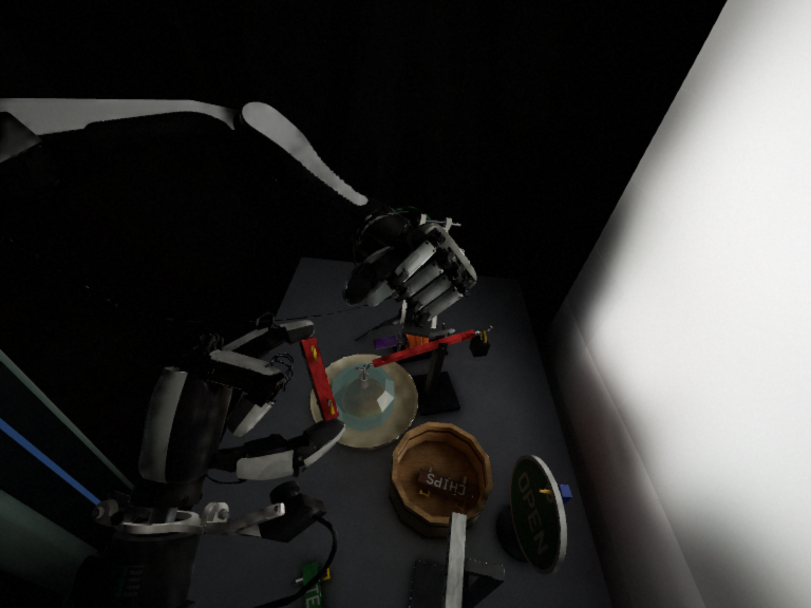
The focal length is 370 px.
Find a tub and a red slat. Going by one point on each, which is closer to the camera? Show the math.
Tub: at (410, 506), depth ~ 50.1 cm
Red slat: at (328, 413), depth ~ 37.0 cm
Comparison: 37.0 < 50.1
Answer: red slat
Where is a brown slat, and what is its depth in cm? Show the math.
Pixel: (454, 489)
Opposite edges: (418, 476), (472, 496)
Size in pixels = sqrt((472 - 418)**2 + (496 - 476)**2) = 58 px
Physical size ~ 8.5 cm
Distance = focal length * physical size / size in pixels = 370 * 8.5 / 58 = 54.2 cm
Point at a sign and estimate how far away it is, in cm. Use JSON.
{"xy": [543, 549], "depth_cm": 46.1}
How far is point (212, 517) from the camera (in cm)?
27.1
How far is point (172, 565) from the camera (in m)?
0.265
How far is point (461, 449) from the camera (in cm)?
61.1
